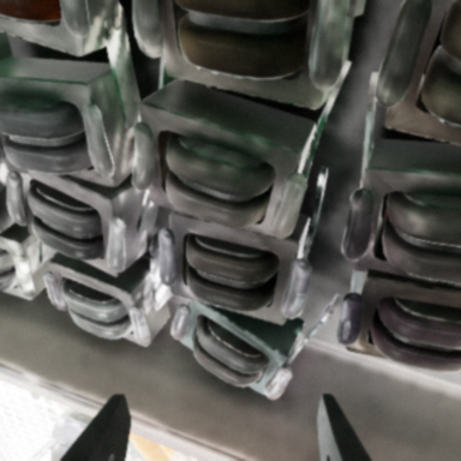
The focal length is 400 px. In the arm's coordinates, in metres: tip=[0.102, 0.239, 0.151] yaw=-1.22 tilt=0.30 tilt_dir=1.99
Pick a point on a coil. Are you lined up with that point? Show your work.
Coil: pixel (244, 351)
Where the gripper would land: (275, 274)
Gap right in the image ≈ -0.002 m
Gap up in the image ≈ -0.009 m
Image right, in the arm's axes = (cos(yaw), sin(yaw)) = (cos(-1.22), sin(-1.22)) = (0.344, -0.939)
Image up, in the arm's axes = (-sin(yaw), cos(yaw)) = (0.939, 0.344)
Move = gap right × image right + gap up × image up = -0.002 × (0.344, -0.939) + (-0.009) × (0.939, 0.344) = (-0.009, -0.001) m
Goal = tip + move = (0.102, 0.239) + (-0.009, -0.001) = (0.093, 0.238) m
Length of the move = √((-0.009)² + (-0.001)²) = 0.009 m
Lined up (within 0.02 m)? 0.009 < 0.02, so yes
